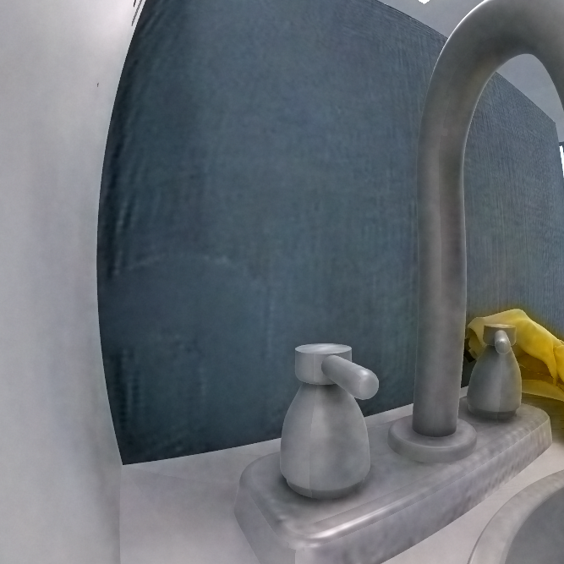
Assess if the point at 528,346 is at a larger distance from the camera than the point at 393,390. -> no
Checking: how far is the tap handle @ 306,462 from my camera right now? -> 8.2 centimetres
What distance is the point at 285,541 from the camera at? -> 6.6 centimetres
